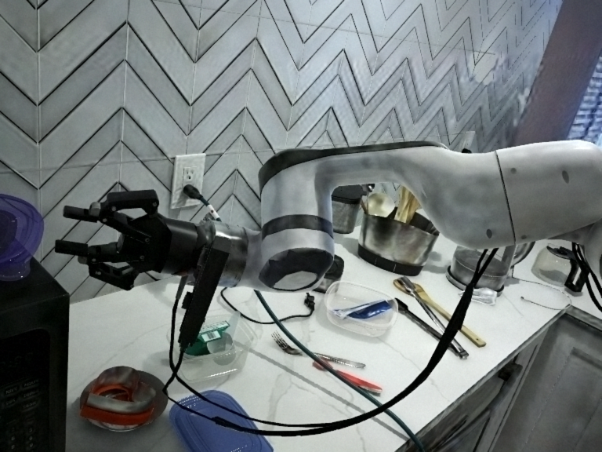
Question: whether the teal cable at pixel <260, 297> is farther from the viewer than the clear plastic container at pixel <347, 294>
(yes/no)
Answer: No

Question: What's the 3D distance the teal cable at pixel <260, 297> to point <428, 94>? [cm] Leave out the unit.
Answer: 102.4

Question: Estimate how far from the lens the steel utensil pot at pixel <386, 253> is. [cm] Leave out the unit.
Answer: 143.4

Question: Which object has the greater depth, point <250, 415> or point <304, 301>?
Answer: point <304, 301>

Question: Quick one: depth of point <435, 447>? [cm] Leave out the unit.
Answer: 110.7

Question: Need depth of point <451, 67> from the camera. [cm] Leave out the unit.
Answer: 172.8

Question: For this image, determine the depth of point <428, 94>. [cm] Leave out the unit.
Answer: 169.6

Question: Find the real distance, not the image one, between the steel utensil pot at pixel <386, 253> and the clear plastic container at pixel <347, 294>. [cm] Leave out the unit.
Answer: 22.4

